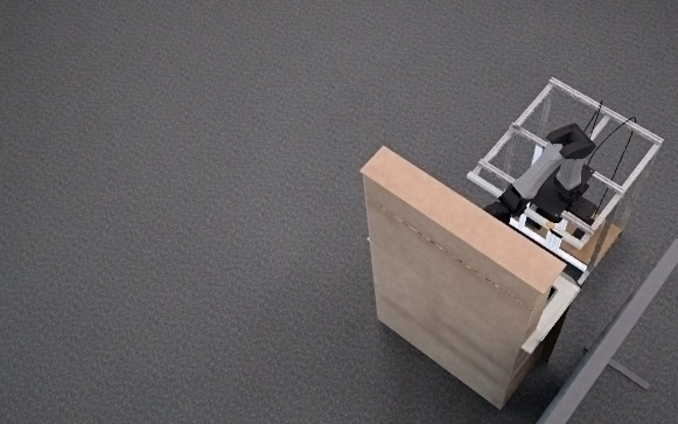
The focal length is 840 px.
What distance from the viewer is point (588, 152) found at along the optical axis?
7.978 ft

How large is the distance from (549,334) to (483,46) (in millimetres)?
1587

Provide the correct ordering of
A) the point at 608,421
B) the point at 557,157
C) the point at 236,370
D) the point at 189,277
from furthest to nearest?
1. the point at 189,277
2. the point at 236,370
3. the point at 608,421
4. the point at 557,157

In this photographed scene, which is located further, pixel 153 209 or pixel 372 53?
pixel 372 53

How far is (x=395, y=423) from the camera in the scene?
3.150 meters

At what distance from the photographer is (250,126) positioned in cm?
387.3

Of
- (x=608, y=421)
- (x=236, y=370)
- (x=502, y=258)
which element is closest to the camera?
(x=502, y=258)

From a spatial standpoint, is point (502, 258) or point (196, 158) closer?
point (502, 258)

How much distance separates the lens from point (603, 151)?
11.998 ft

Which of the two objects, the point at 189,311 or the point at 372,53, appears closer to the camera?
the point at 189,311

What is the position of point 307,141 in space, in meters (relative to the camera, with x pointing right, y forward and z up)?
(-0.143, 3.806, 0.318)

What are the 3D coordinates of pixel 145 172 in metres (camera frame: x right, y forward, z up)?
(-0.871, 3.795, 0.179)

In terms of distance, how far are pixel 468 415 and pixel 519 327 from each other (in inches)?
32.39

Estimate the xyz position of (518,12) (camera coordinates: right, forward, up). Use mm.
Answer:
(884, 4084, 982)

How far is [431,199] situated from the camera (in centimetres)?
234.3

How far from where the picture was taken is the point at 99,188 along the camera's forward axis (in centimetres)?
377.2

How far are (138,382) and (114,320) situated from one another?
293mm

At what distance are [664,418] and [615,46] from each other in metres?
1.779

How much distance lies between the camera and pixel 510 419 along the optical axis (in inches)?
122.83

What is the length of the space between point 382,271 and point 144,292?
1135 mm

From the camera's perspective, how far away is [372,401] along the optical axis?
3.198 metres

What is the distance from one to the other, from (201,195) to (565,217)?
5.481 feet

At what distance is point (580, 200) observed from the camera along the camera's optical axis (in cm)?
276.0
